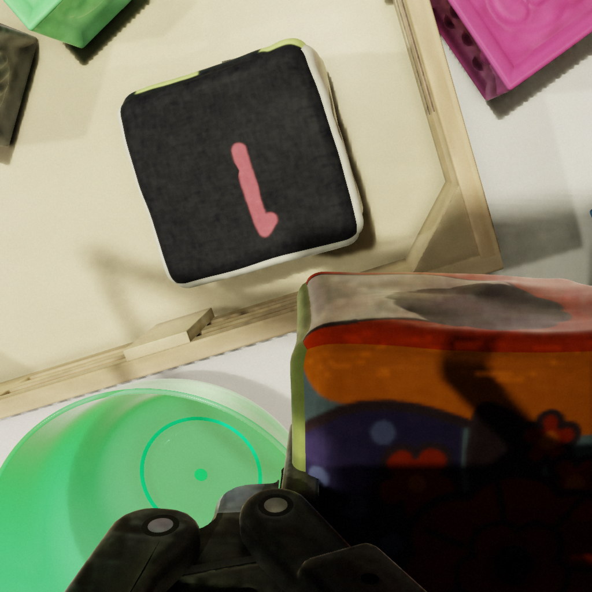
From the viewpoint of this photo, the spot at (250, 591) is 4.4 inches away.
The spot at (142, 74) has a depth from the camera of 13.0 inches.
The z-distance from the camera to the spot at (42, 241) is 13.8 inches.
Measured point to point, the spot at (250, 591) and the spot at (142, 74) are 10.8 inches apart.
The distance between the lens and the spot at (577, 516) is 5.1 inches.
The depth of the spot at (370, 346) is 5.0 inches.
